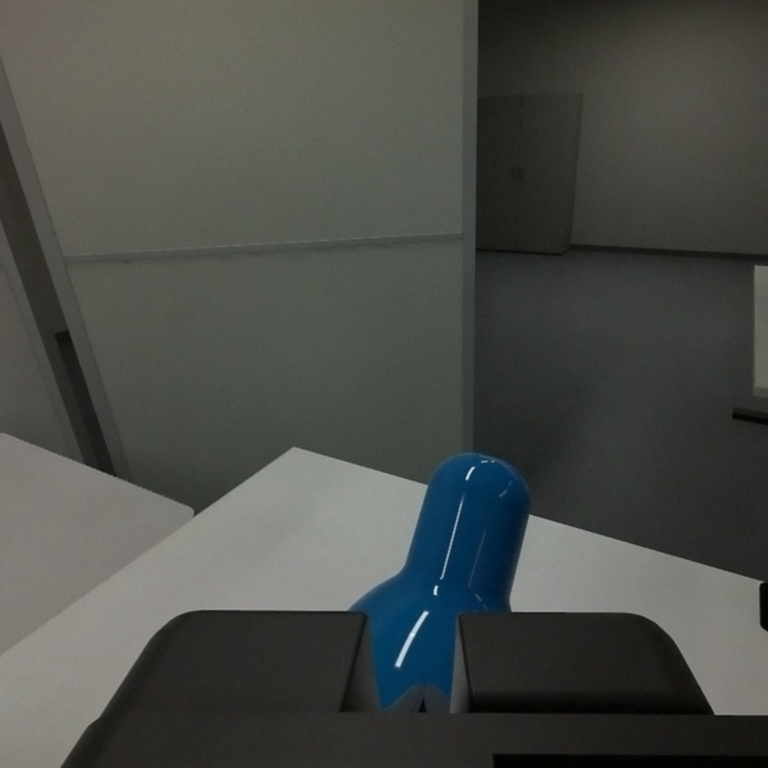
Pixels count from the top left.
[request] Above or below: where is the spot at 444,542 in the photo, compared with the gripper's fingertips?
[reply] Above.
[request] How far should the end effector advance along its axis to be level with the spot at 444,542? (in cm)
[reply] 8.8 cm.
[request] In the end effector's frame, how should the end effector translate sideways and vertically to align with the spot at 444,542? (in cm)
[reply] 0.8 cm right, 1.3 cm down.
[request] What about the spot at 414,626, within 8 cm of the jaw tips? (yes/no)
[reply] Yes.
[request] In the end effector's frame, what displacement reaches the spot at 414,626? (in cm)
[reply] 0.5 cm left, 3.1 cm down, 5.8 cm forward.
